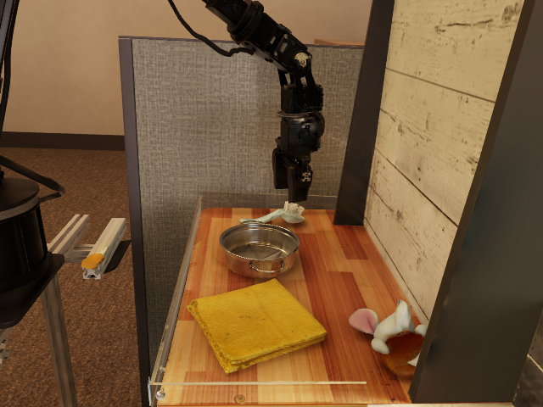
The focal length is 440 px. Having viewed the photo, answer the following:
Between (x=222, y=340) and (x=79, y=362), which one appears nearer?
(x=222, y=340)

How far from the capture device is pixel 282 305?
440 millimetres

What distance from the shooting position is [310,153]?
551mm

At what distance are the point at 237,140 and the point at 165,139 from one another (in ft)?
0.370

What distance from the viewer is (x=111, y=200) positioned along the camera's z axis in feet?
6.752

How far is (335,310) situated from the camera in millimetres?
455

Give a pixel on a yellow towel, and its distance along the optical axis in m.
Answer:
[244, 323], 0.410 m

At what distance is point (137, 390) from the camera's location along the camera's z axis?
1016mm

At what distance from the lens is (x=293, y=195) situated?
559 millimetres

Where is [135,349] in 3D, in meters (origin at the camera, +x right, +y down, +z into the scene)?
(-0.352, 0.378, 1.140)

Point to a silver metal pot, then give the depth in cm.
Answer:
(252, 257), 54.8 cm

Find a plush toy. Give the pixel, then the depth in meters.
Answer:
(407, 339), 0.376 meters

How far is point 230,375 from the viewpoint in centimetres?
36.5

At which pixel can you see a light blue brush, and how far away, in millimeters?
[291,214], 636 millimeters

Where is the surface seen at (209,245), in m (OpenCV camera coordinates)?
(-0.081, 0.055, 0.574)

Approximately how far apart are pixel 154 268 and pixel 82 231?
164 millimetres

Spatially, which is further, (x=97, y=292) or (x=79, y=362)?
(x=97, y=292)

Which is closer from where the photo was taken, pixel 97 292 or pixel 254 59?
pixel 254 59

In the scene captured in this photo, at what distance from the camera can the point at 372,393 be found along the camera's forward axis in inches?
13.91

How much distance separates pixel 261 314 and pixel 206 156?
340mm

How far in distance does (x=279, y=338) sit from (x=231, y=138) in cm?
38.0
